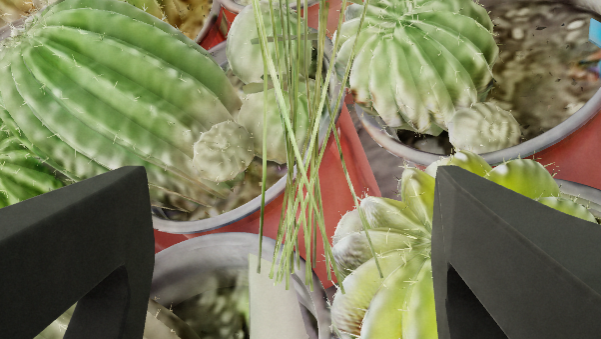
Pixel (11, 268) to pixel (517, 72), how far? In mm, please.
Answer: The actual distance between pixel (11, 268) and pixel (517, 72) is close to 308 mm.
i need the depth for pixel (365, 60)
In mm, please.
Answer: The distance from the camera to pixel (365, 60) comes out to 306 mm.
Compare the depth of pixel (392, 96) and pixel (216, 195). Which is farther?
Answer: From the camera's viewpoint, the farther of pixel (392, 96) and pixel (216, 195) is pixel (216, 195).
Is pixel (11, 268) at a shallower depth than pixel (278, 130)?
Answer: Yes.
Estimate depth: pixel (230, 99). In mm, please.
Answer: From the lens, pixel (230, 99) is about 372 mm away.
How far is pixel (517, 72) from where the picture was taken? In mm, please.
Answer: Along the camera's viewing axis, pixel (517, 72) is 351 mm out.
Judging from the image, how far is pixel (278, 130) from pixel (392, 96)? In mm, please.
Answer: As the crow flies, pixel (278, 130) to pixel (392, 96) is 58 mm.
